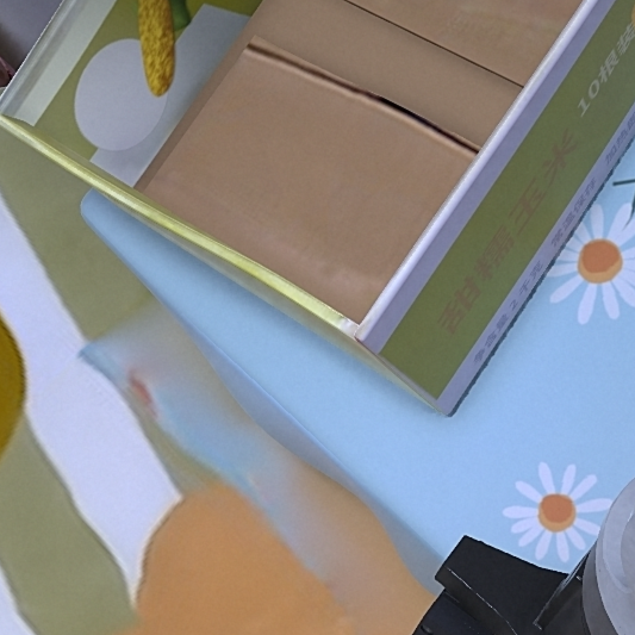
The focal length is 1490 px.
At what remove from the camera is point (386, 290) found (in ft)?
2.122

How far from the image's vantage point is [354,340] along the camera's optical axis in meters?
0.648

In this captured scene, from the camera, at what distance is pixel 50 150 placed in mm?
744

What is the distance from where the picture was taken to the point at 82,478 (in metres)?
1.031

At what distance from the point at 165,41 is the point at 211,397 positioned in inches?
11.08

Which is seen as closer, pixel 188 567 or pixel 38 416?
pixel 188 567

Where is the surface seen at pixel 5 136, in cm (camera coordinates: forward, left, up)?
(116.0, 23.5, 13.6)

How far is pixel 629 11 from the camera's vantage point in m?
0.692

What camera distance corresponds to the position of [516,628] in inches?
20.29

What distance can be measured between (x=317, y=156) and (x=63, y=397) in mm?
324

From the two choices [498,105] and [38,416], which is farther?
[38,416]

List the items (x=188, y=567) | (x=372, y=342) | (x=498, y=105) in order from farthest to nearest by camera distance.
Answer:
(x=188, y=567)
(x=498, y=105)
(x=372, y=342)

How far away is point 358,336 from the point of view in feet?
2.116

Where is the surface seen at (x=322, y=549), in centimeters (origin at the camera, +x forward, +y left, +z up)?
(95.4, -0.3, -14.9)

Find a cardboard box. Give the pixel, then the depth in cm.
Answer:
(437, 125), 80.8 cm

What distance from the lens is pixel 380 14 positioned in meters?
0.848

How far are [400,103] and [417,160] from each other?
0.141ft

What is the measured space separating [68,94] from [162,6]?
2.87 inches
